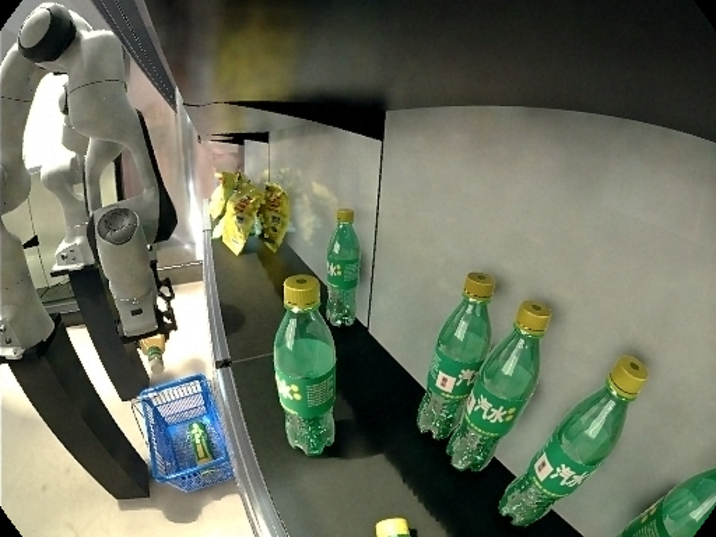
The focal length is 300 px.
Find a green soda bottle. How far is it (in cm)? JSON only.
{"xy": [305, 390], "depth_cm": 25.8}
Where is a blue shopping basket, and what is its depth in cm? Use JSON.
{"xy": [165, 457], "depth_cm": 68.7}
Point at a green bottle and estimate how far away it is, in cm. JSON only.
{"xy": [457, 332], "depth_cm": 28.1}
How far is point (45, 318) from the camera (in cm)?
38.8
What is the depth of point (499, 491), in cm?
25.9
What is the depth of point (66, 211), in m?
0.635
